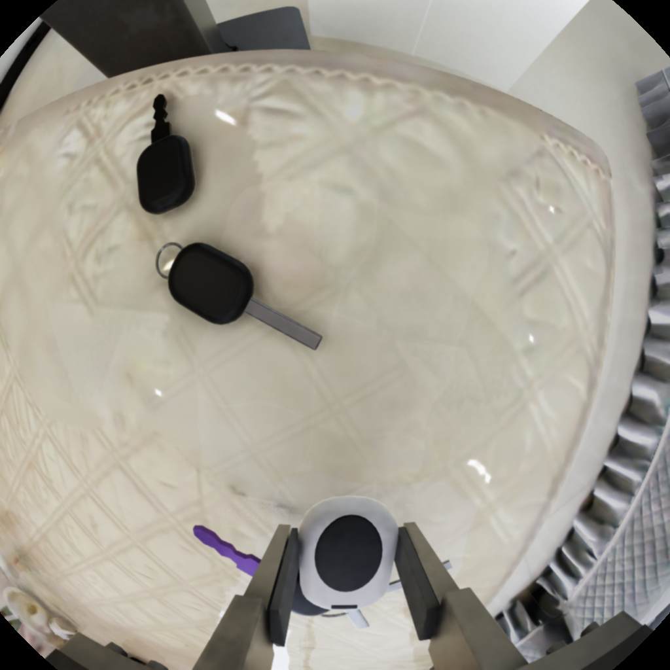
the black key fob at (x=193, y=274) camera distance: 10.1 cm.
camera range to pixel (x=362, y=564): 7.8 cm.
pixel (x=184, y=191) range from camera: 9.9 cm.
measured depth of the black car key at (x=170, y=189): 9.7 cm.
